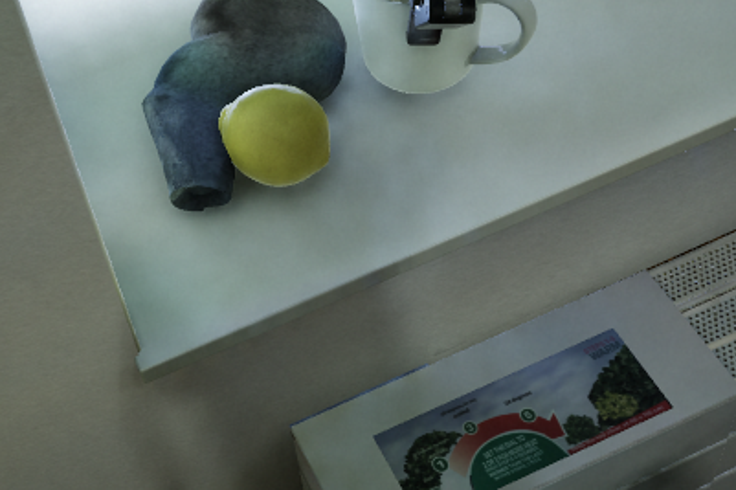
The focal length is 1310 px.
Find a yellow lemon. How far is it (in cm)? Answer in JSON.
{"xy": [279, 120], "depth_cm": 85.1}
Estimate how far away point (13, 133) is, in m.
0.652
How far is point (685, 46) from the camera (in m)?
0.925
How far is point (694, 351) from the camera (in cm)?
95.7
